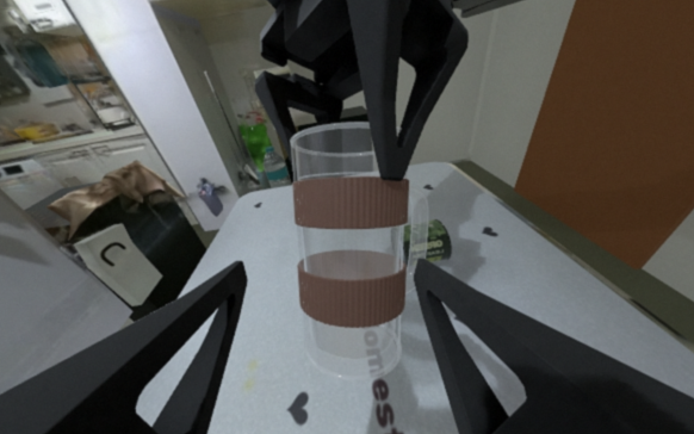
> What's the distance to the clear mug at (345,259) from the camera position in centimeters? Round it. Say it as you would aloud.
Eleven centimetres.
> Can you tell if the spot at (217,196) is closer to the camera than the spot at (309,183)?
No.
> Distance of the spot at (329,93) from camera < 12 centimetres?
No.
> What's the range from the camera to the water bottle at (272,157) in centimeters? Round it. Say it as you would aloud.
One hundred fifty-eight centimetres.
> Need depth of the spot at (180,431) from the camera. I need it in centimeters. Round it. Say it as you would aloud.
Seven centimetres.
> From where this photo was taken, how far away is the spot at (477,378) in centimeters? Round it. Say it as you would aloud.
Nine centimetres.
> The clear mug at (345,259) to the spot at (180,431), how far in centimeters? Round it. Say it as you would aloud.
Eight centimetres.
